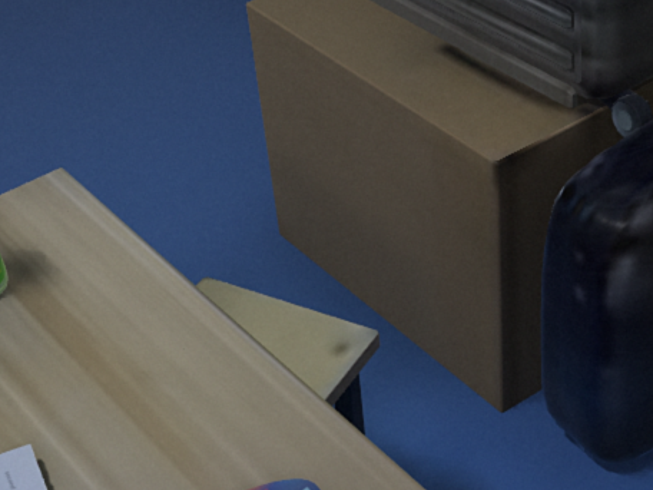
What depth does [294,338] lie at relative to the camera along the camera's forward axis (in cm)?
195.7

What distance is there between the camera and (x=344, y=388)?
74.73 inches

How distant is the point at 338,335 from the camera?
6.410 ft

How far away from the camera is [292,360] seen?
1.923 meters

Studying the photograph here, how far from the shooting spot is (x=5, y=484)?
4.478 feet
